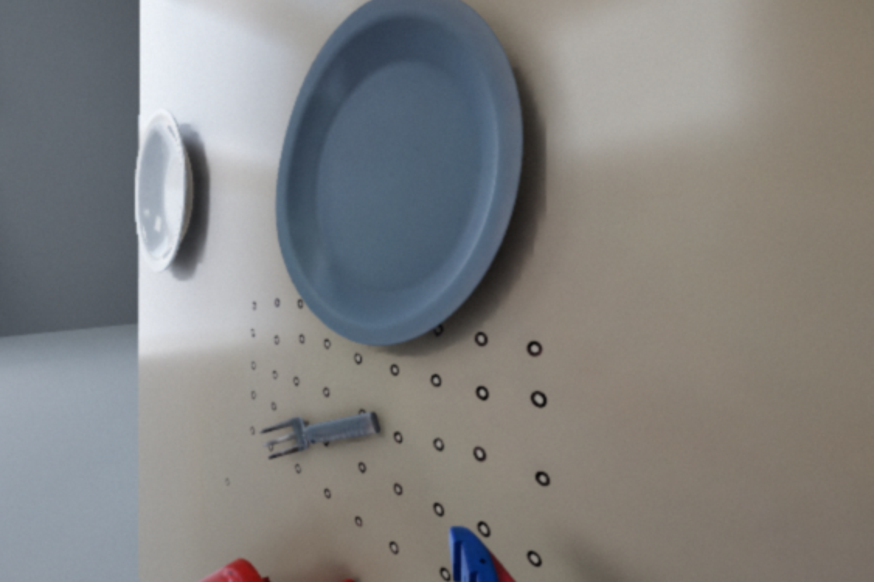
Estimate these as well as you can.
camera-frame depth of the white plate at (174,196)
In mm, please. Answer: 409 millimeters
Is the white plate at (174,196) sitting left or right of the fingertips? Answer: left
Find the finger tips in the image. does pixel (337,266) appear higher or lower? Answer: higher
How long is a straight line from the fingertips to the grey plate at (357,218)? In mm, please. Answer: 148 millimeters
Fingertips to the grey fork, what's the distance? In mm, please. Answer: 98 millimeters
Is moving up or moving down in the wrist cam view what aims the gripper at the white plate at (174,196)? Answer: up
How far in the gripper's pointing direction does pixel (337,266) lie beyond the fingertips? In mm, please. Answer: 123 millimeters
